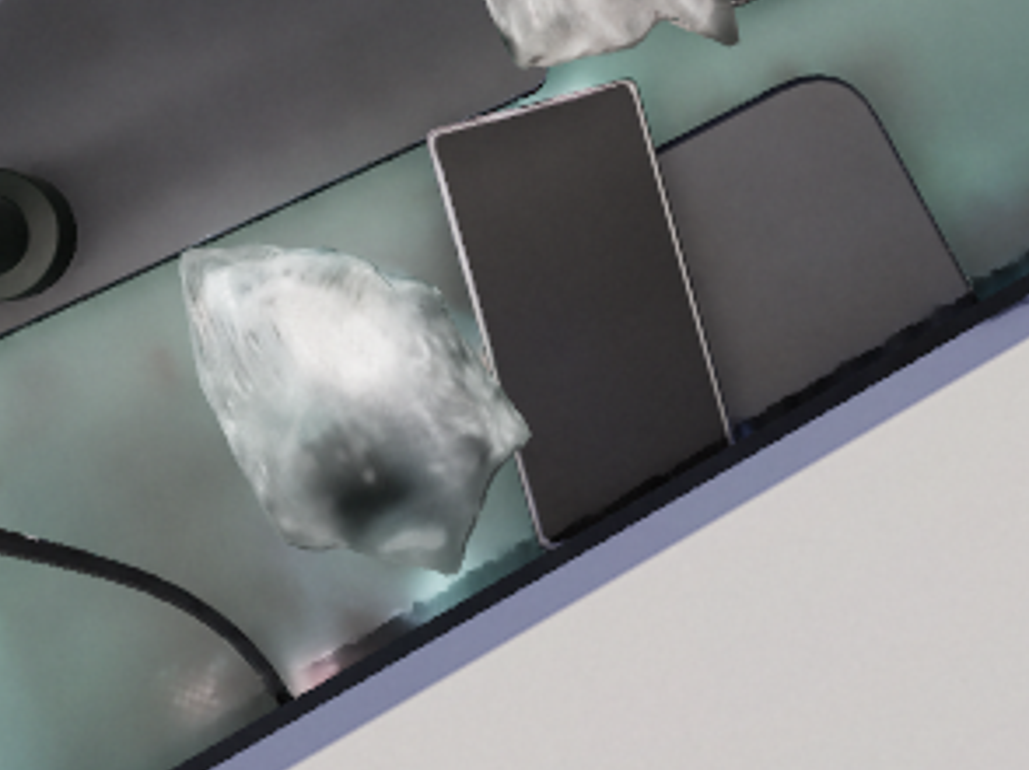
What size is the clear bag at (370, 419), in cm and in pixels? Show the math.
Actual size ≈ 13.0 cm
Edges: (285, 249), (449, 576)
Apparent size = √((449 − 285)² + (576 − 249)²) = 366 px
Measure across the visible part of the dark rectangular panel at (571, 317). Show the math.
Actual size ≈ 8.1 cm
Edges: (483, 342), (692, 284)
Apparent size = √((692 − 483)² + (342 − 284)²) = 217 px
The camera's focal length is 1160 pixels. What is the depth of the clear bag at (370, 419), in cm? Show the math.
Depth = focal length × actual size / apparent size = 1160 × 13.0 / 366 = 41.2 cm
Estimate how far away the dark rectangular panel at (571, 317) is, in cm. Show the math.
Depth = focal length × actual size / apparent size = 1160 × 8.1 / 217 = 43.3 cm
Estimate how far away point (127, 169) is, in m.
0.427
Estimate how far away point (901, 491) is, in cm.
29.3
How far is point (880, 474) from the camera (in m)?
0.310
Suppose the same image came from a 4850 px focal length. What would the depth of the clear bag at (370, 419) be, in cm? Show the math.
Depth = focal length × actual size / apparent size = 4850 × 13.0 / 366 = 172.3 cm
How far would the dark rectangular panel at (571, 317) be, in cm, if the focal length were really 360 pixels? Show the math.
Depth = focal length × actual size / apparent size = 360 × 8.1 / 217 = 13.4 cm
